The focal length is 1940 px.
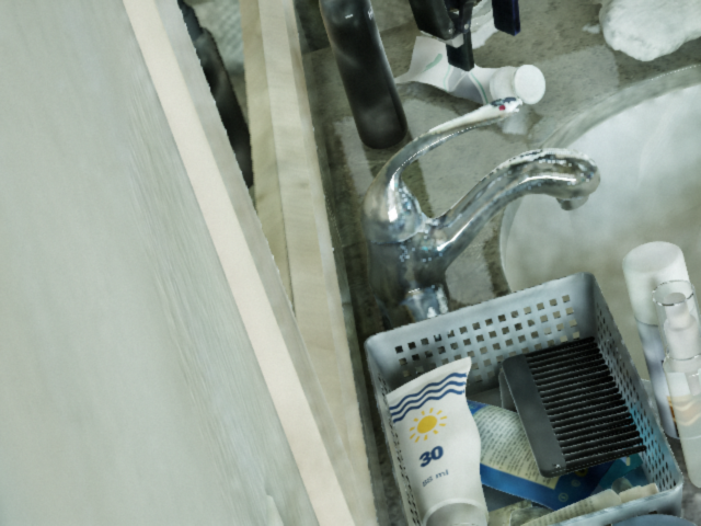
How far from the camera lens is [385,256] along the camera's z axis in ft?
4.27

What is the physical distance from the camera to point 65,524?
0.45 m

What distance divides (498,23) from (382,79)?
104 millimetres

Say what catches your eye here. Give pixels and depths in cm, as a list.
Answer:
- black bottle (355,46): 148.2 cm
- black comb (592,419): 111.8 cm
- tap lever (394,218): 128.7 cm
- faucet (409,294): 131.1 cm

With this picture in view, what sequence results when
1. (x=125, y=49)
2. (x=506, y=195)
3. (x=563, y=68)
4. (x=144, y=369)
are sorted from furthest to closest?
(x=563, y=68) > (x=506, y=195) > (x=125, y=49) > (x=144, y=369)

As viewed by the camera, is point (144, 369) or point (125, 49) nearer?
point (144, 369)

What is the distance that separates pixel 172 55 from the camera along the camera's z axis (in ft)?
2.59

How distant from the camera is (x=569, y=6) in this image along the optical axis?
65.07 inches

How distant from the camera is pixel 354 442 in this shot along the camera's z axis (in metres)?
1.02

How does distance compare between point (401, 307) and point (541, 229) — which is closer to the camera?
point (401, 307)

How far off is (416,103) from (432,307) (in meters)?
0.32

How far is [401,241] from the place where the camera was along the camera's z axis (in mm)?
1295

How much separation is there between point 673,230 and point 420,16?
26.8 cm

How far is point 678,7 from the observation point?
150.3 cm

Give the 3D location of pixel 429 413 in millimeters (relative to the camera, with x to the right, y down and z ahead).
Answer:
(47, 88, 1143)

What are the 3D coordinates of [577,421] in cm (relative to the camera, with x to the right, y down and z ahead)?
(13.1, 9.1, 111.8)

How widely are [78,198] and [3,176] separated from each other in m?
0.09

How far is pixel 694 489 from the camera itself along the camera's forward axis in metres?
1.09
